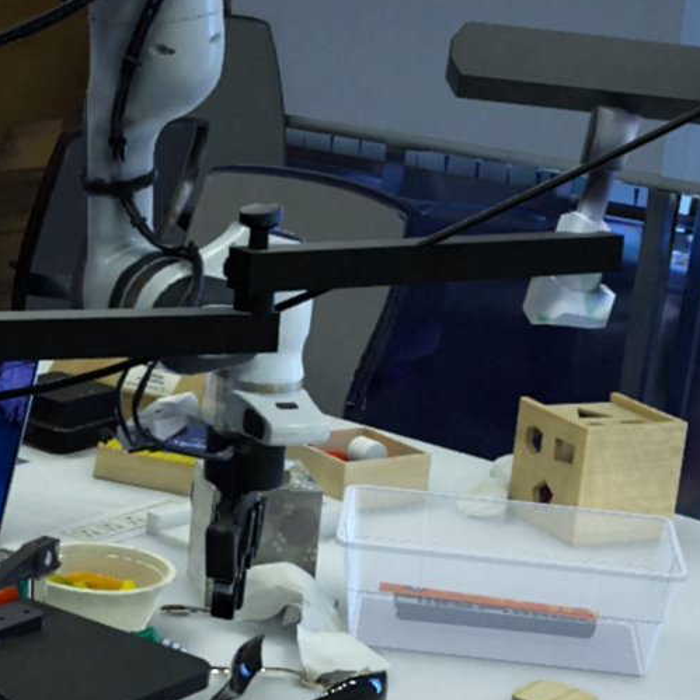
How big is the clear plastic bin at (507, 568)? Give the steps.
Real size ~ 31.2 cm
Edges: (343, 564), (671, 599)
Apparent size = sqrt((671 - 343)**2 + (599 - 564)**2) = 330 px
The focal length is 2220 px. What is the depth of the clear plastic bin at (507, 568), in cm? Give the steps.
Distance from the camera = focal length * real size / apparent size = 2220 * 31.2 / 330 = 209.9 cm
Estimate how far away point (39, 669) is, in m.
1.675
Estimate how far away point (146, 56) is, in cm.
177.7
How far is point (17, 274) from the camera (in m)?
3.763
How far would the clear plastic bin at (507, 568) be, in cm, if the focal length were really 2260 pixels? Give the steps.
Distance from the camera = focal length * real size / apparent size = 2260 * 31.2 / 330 = 213.7 cm
